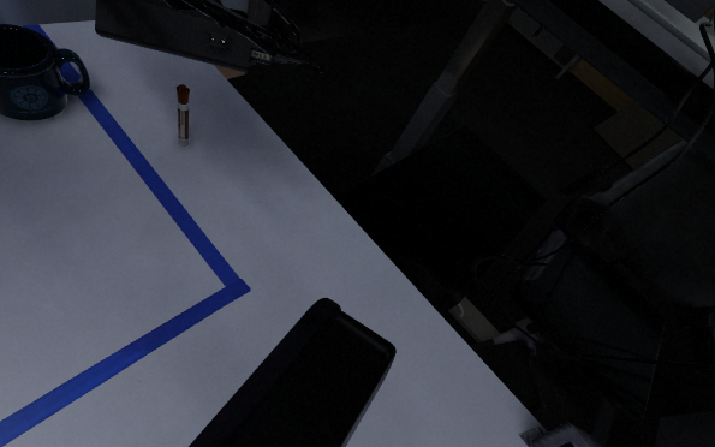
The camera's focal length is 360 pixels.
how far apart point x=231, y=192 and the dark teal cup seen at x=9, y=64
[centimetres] 37.2cm
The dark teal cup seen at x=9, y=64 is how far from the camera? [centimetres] 56.5cm
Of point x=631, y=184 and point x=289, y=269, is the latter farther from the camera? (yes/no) No
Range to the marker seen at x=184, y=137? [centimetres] 62.3cm
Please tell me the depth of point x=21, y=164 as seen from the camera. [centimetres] 52.6cm
